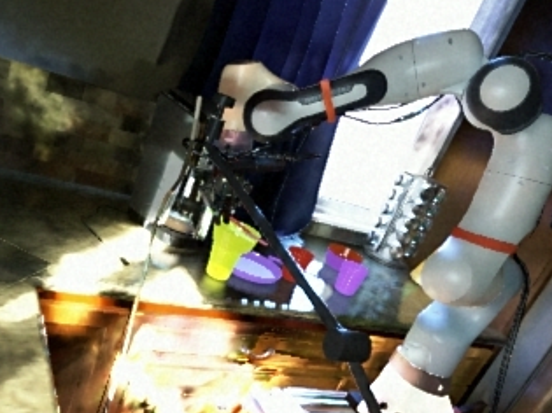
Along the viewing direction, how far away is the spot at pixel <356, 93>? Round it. 1.02 m
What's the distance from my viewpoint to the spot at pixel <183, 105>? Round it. 1.37 m
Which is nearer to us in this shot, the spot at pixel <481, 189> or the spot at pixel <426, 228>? the spot at pixel <481, 189>
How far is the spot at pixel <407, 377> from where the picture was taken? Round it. 1.05 m
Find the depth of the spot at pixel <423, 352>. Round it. 1.05 m
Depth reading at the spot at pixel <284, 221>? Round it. 1.76 m
